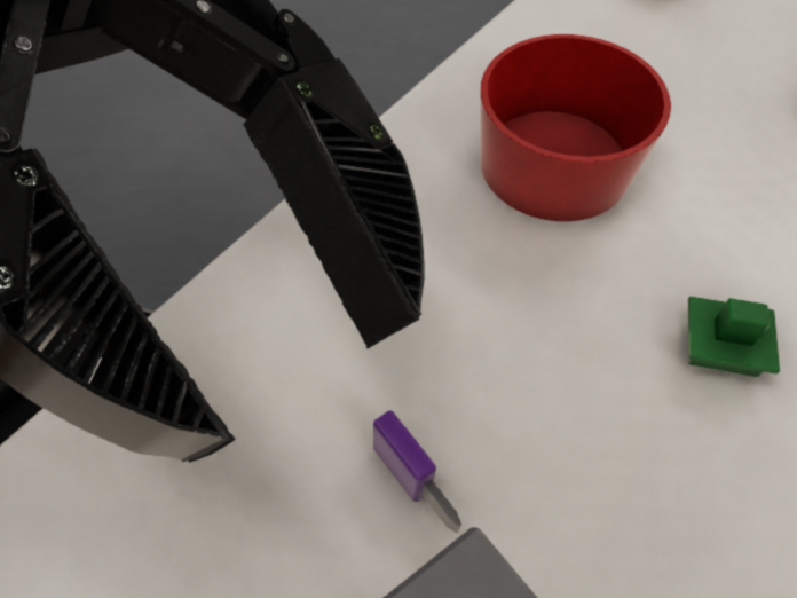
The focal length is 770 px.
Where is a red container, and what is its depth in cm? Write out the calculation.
Pixel: (549, 115)
Endpoints: (575, 34), (575, 221)
Apparent span = 221 - 34 = 187 px
True span ≈ 8.6 cm
Depth = focal length * true span / apparent span = 770 * 8.6 / 187 = 35.4 cm
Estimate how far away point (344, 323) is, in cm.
31.9
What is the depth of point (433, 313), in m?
0.320
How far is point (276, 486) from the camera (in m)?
0.280
